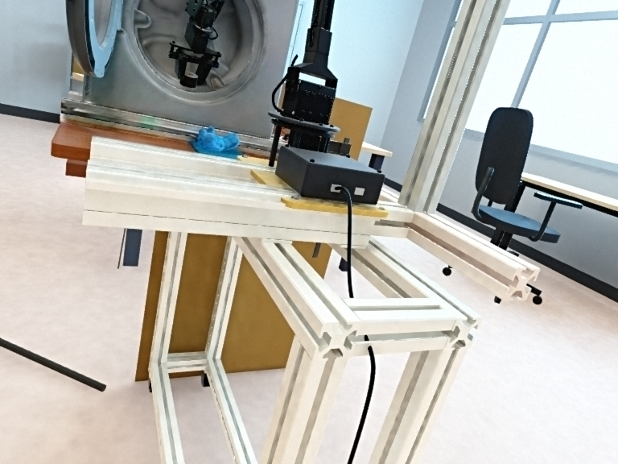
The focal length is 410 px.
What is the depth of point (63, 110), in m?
0.706
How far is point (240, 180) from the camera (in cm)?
54.2
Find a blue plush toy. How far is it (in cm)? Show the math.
Location: (220, 143)
Edges: (198, 135), (238, 145)
Span in the image = √((238 − 198)² + (145 − 135)²) = 41 px
Actual span ≈ 7.4 cm
Distance from the camera = focal length × actual span / span in the image = 410 × 7.4 / 41 = 74.0 cm
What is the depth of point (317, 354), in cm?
33.5
